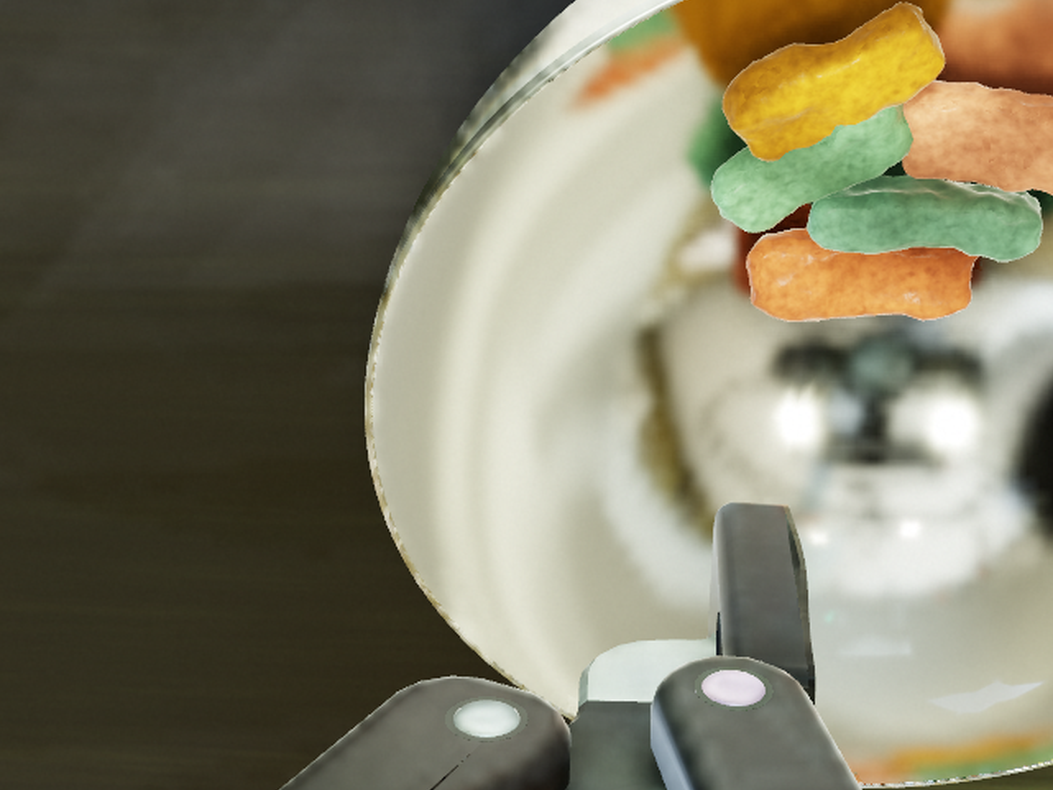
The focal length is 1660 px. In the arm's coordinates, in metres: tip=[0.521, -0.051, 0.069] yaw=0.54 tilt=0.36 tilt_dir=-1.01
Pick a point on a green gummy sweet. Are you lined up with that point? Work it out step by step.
Green gummy sweet: at (853, 163)
Spot straight below the gripper: (865, 163)
Error right in the image ≈ -0.004 m
Error up in the image ≈ 0.003 m
Image right, in the arm's axes = (cos(yaw), sin(yaw)) = (cos(0.54), sin(0.54)) = (0.858, 0.514)
Image up, in the arm's axes = (-sin(yaw), cos(yaw)) = (-0.514, 0.858)
Move = error right × image right + error up × image up = -0.004 × (0.858, 0.514) + 0.003 × (-0.514, 0.858) = (-0.005, 0.001) m
New position = tip + move = (0.521, -0.051) + (-0.005, 0.001) = (0.516, -0.050) m
Distance to move = √((-0.005)² + 0.001²) = 0.005 m
Lined up (within 0.02 m)? 0.005 < 0.02, so yes
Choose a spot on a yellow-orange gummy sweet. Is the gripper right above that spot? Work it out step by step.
Yellow-orange gummy sweet: at (873, 55)
Spot straight below the gripper: (865, 163)
Error right in the image ≈ -0.004 m
Error up in the image ≈ 0.021 m
Image right, in the arm's axes = (cos(yaw), sin(yaw)) = (cos(0.54), sin(0.54)) = (0.858, 0.514)
Image up, in the arm's axes = (-sin(yaw), cos(yaw)) = (-0.514, 0.858)
Move = error right × image right + error up × image up = -0.004 × (0.858, 0.514) + 0.021 × (-0.514, 0.858) = (-0.014, 0.016) m
New position = tip + move = (0.521, -0.051) + (-0.014, 0.016) = (0.507, -0.035) m
Distance to move = √((-0.014)² + 0.016²) = 0.021 m
Lined up (within 0.02 m)? 0.021 ≥ 0.02, so no
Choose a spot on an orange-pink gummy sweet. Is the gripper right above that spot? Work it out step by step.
Orange-pink gummy sweet: at (1007, 120)
Spot straight below the gripper: (865, 163)
Error right in the image ≈ 0.014 m
Error up in the image ≈ 0.012 m
Image right, in the arm's axes = (cos(yaw), sin(yaw)) = (cos(0.54), sin(0.54)) = (0.858, 0.514)
Image up, in the arm's axes = (-sin(yaw), cos(yaw)) = (-0.514, 0.858)
Move = error right × image right + error up × image up = 0.014 × (0.858, 0.514) + 0.012 × (-0.514, 0.858) = (0.006, 0.017) m
New position = tip + move = (0.521, -0.051) + (0.006, 0.017) = (0.527, -0.034) m
Distance to move = √(0.006² + 0.017²) = 0.018 m
Lined up (within 0.02 m)? 0.018 < 0.02, so yes
